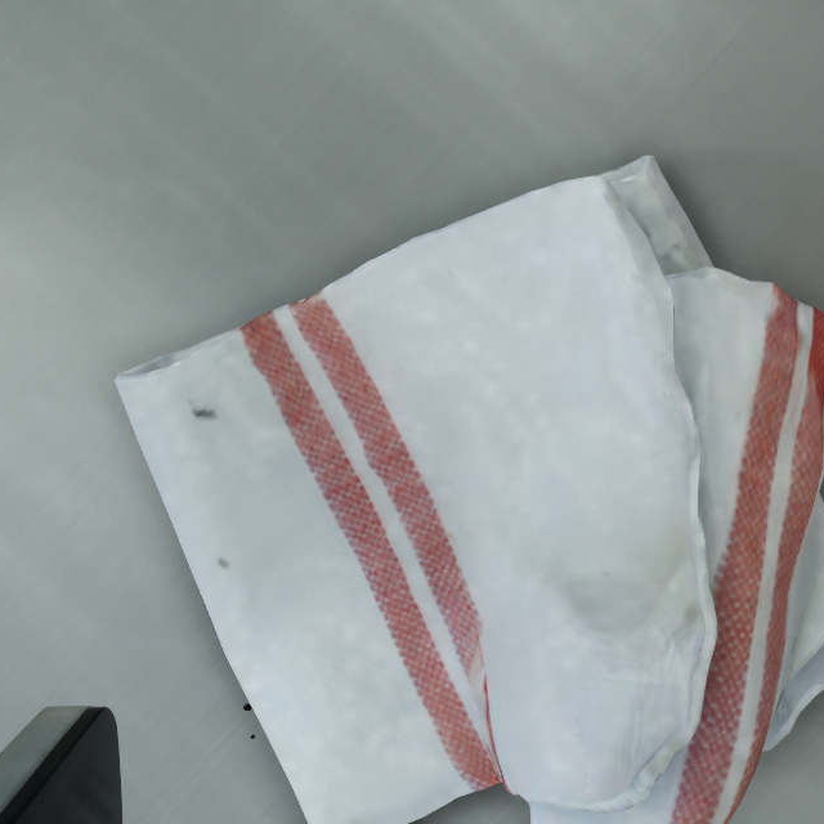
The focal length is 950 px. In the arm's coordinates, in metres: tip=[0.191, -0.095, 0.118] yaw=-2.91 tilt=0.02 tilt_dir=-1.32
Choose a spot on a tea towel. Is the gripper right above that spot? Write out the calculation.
Tea towel: at (558, 556)
Where the gripper would land: (473, 510)
Error right in the image ~ 0.019 m
Error up in the image ~ -0.007 m
Image right, in the arm's axes = (cos(yaw), sin(yaw)) = (cos(-2.91), sin(-2.91)) = (-0.973, -0.230)
Image up, in the arm's axes = (-sin(yaw), cos(yaw)) = (0.230, -0.973)
Move = error right * image right + error up * image up = 0.019 * (-0.973, -0.230) + (-0.007) * (0.230, -0.973) = (-0.020, 0.002) m
Target = tip + move = (0.191, -0.095) + (-0.020, 0.002) = (0.171, -0.093) m
Distance to move = sqrt((-0.020)**2 + 0.002**2) = 0.02010 m
Lined up (within 0.02 m)? 0.02010 >= 0.02, so no
